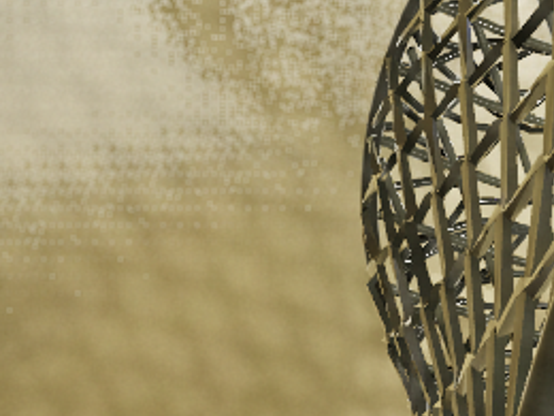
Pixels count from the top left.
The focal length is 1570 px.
Operator: which one closer to camera, the surface at (548,327) or the surface at (226,5)?
Robot: The surface at (548,327).
Operator: between the surface at (258,30) and the surface at (506,112) which is further from camera
Robot: The surface at (258,30).
Operator: What's the straight distance from the surface at (506,112) over to the surface at (1,304) (millimetres)?
Robot: Around 156 mm.
